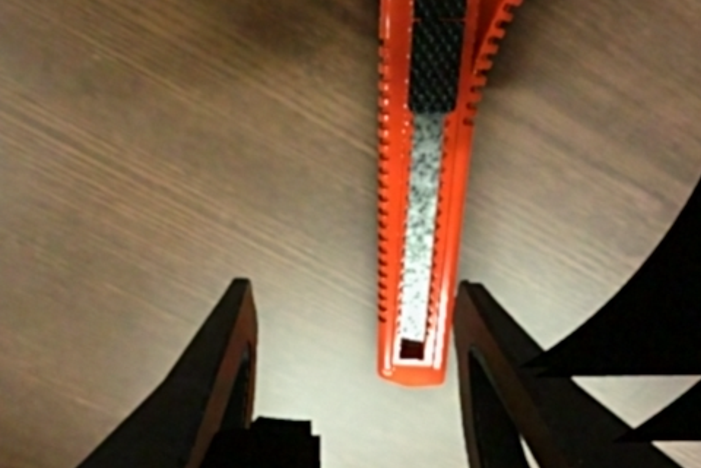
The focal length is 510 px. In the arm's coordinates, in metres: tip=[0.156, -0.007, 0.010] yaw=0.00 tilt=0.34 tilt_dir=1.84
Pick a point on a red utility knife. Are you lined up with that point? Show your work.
Red utility knife: pixel (419, 199)
Where the gripper would land: (363, 210)
Gap right in the image ≈ 0.017 m
Gap up in the image ≈ 0.007 m
Image right, in the arm's axes = (cos(yaw), sin(yaw)) = (cos(0.00), sin(0.00)) = (1.000, 0.000)
Image up, in the arm's axes = (-sin(yaw), cos(yaw)) = (0.000, 1.000)
Move = gap right * image right + gap up * image up = 0.017 * (1.000, 0.000) + 0.007 * (0.000, 1.000) = (0.017, 0.007) m
Goal = tip + move = (0.156, -0.007) + (0.017, 0.007) = (0.173, 0.000) m
Distance to move = sqrt(0.017^2 + 0.007^2) = 0.018 m
Lined up (within 0.02 m)? 0.018 < 0.02, so yes
